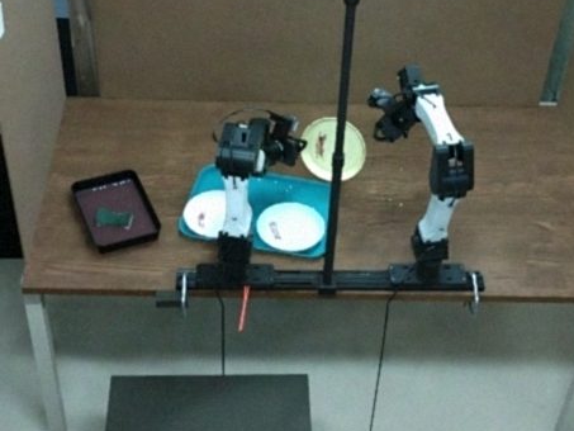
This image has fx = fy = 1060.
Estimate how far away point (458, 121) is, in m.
3.294
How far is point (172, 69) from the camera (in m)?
3.206
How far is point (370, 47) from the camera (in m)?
3.183
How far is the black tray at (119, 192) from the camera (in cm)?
288.4
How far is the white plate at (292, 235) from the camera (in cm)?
286.4
